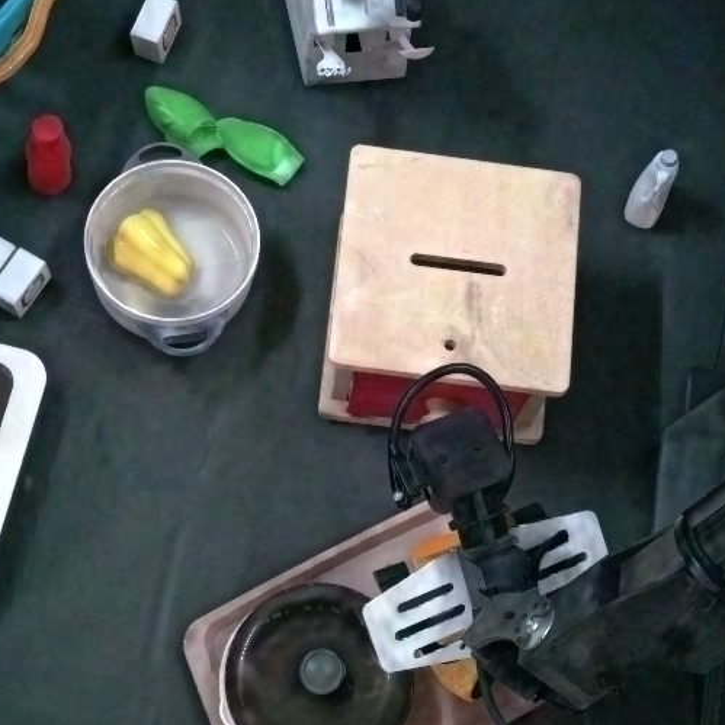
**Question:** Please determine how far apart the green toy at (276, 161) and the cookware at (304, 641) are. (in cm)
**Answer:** Looks like 35 cm.

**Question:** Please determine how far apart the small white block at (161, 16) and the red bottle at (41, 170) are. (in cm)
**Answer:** Looks like 14 cm.

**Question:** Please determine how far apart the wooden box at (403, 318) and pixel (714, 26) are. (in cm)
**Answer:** Looks like 39 cm.

